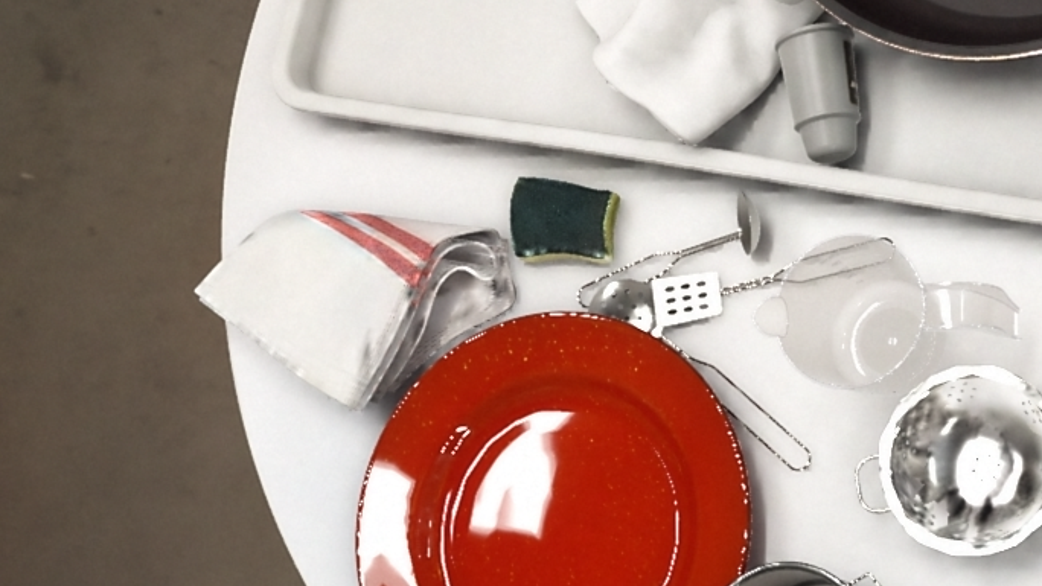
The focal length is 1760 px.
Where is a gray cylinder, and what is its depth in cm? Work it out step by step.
Location: (826, 113)
Opposite edges: (813, 24), (823, 162)
Apparent span = sqrt((823 - 813)^2 + (162 - 24)^2) = 138 px
Actual span ≈ 7.7 cm
Depth = focal length * actual span / apparent span = 1760 * 7.7 / 138 = 98.2 cm
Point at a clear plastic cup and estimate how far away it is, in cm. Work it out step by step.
Location: (858, 317)
Opposite edges: (859, 392), (912, 263)
Apparent span = sqrt((912 - 859)^2 + (392 - 263)^2) = 139 px
Actual span ≈ 7.3 cm
Depth = focal length * actual span / apparent span = 1760 * 7.3 / 139 = 92.4 cm
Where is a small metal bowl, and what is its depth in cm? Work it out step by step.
Location: (981, 425)
Opposite edges: (919, 540), (1026, 381)
Apparent span = sqrt((1026 - 919)^2 + (540 - 381)^2) = 192 px
Actual span ≈ 10.1 cm
Depth = focal length * actual span / apparent span = 1760 * 10.1 / 192 = 92.6 cm
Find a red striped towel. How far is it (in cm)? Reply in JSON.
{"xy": [311, 318], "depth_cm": 108.7}
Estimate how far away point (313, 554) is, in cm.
111.3
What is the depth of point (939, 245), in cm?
99.7
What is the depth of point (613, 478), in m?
1.044
